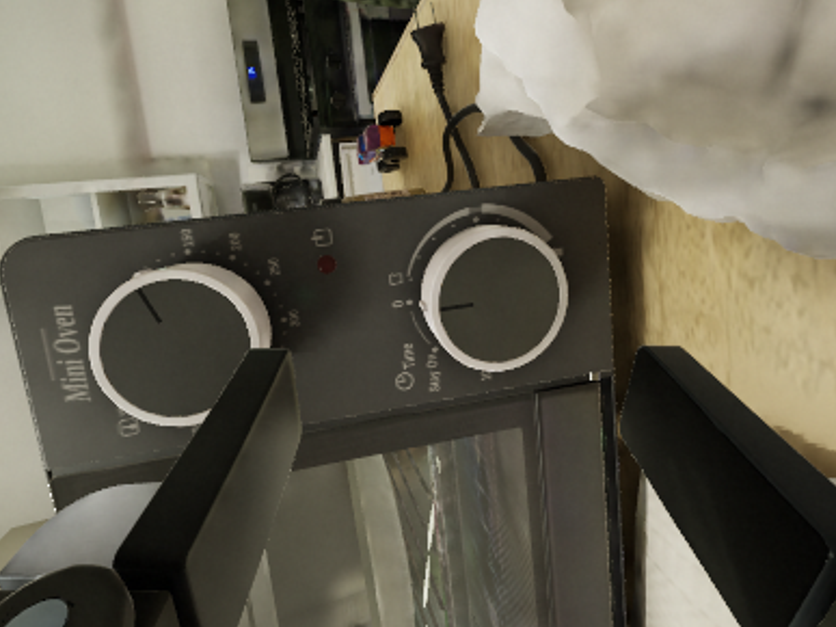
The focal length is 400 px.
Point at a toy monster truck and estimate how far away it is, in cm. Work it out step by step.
Pixel: (392, 156)
Edges: (382, 112), (382, 172)
Size in pixels = 172 − 112 = 60 px
True size ≈ 6.7 cm
Distance from the camera = focal length × true size ÷ size in pixels = 400 × 6.7 ÷ 60 = 44.7 cm
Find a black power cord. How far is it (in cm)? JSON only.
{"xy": [428, 33], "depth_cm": 29.0}
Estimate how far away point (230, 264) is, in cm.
12.0
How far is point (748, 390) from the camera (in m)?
0.121
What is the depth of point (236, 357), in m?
0.107
